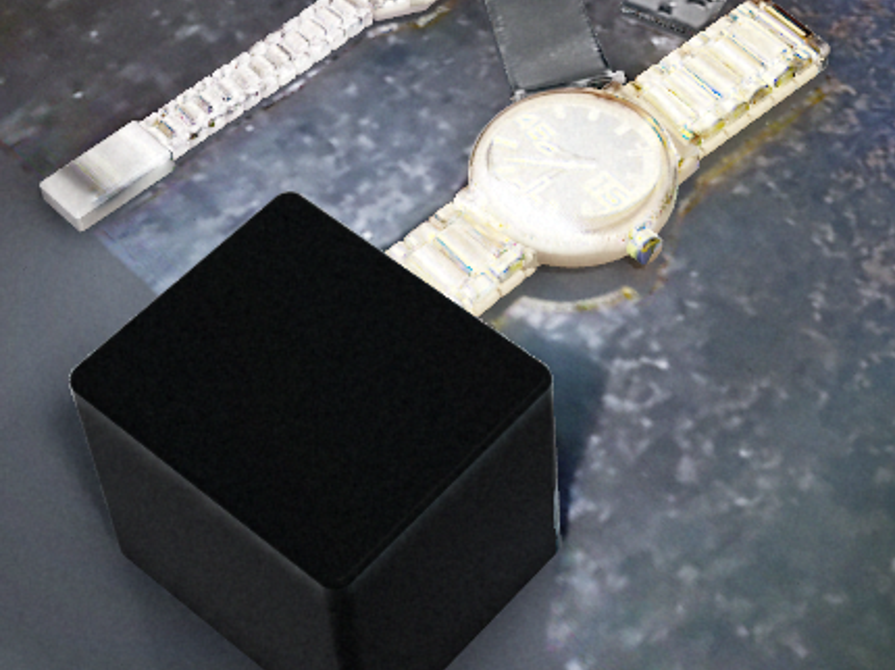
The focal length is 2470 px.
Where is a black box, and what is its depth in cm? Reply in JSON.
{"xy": [431, 504], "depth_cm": 45.8}
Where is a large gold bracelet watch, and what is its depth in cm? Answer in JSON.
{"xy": [621, 167], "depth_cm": 57.7}
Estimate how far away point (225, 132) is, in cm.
59.8
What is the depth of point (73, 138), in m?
0.60
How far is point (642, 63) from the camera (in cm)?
61.4
